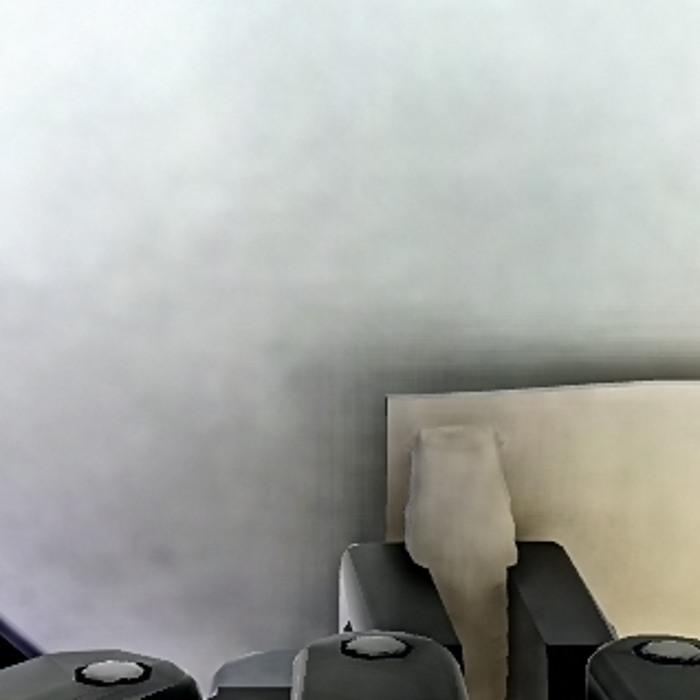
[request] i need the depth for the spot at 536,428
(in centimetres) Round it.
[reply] Roughly 16 cm.
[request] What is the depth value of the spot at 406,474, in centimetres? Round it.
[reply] It's 16 cm away.
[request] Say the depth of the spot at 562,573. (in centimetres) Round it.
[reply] 15 cm, roughly.
